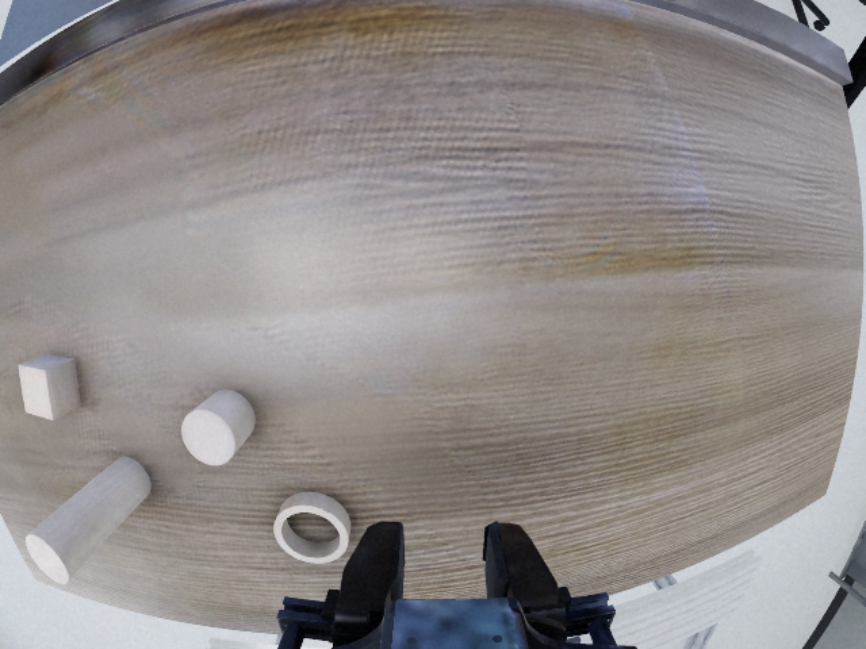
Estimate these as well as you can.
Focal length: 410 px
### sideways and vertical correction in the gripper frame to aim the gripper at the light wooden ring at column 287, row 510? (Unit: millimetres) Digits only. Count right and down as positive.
-80, 22

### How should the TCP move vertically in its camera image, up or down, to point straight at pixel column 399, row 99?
up

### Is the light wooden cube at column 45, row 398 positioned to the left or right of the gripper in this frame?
left

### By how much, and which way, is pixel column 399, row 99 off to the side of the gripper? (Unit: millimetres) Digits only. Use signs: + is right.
-20

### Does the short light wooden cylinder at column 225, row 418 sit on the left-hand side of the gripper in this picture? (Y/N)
Y.

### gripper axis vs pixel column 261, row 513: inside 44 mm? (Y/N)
N.

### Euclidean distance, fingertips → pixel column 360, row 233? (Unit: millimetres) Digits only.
139

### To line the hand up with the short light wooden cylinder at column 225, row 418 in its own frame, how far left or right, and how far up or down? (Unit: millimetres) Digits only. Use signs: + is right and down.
-98, -36

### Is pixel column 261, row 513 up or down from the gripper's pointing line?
down

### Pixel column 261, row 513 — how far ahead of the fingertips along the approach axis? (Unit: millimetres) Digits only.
59

